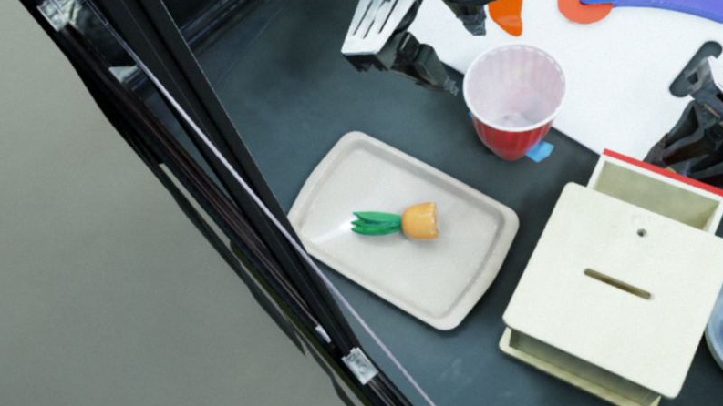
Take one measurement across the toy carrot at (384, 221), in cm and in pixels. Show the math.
Physical size ≈ 9.5 cm
Opposite edges: (353, 221), (439, 221)
Apparent size = 439 - 353 = 86 px
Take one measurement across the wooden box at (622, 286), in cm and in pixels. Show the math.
Physical size ≈ 22.0 cm
Opposite edges: (575, 387), (676, 173)
Apparent size = √((676 - 575)² + (387 - 173)²) = 237 px
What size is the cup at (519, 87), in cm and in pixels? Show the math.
Physical size ≈ 10.5 cm
Opposite edges: (476, 131), (553, 53)
Apparent size = √((553 - 476)² + (131 - 53)²) = 110 px
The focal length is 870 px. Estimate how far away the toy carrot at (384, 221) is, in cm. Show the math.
Distance from the camera = focal length × physical size / apparent size = 870 × 9.5 / 86 = 96.1 cm
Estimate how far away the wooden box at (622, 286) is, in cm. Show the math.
Distance from the camera = focal length × physical size / apparent size = 870 × 22.0 / 237 = 80.8 cm
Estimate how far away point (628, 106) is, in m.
0.923
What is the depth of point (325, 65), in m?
1.036
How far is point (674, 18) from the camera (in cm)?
94.8
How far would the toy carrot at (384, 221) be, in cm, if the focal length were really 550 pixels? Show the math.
Distance from the camera = focal length × physical size / apparent size = 550 × 9.5 / 86 = 60.8 cm
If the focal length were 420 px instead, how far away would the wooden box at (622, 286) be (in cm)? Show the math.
Distance from the camera = focal length × physical size / apparent size = 420 × 22.0 / 237 = 39.0 cm
